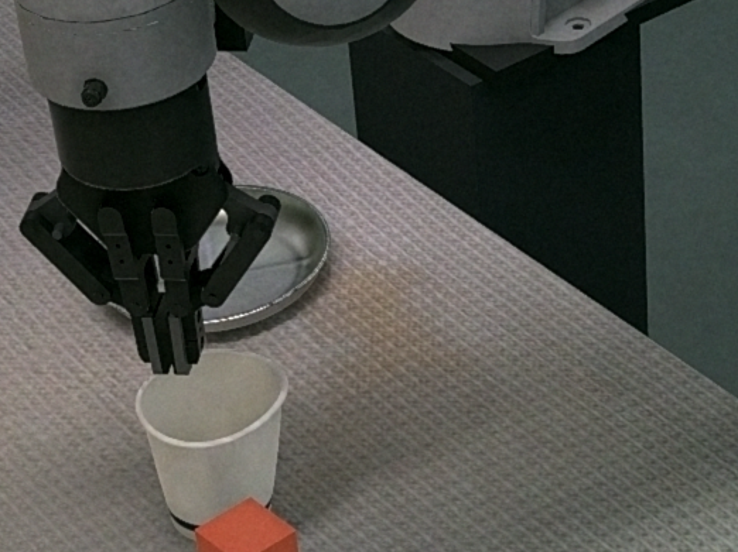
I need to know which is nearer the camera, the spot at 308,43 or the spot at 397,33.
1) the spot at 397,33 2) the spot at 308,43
2

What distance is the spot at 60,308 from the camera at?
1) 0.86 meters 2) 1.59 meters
2

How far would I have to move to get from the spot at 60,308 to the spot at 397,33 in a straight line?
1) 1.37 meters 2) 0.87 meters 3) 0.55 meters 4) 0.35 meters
4

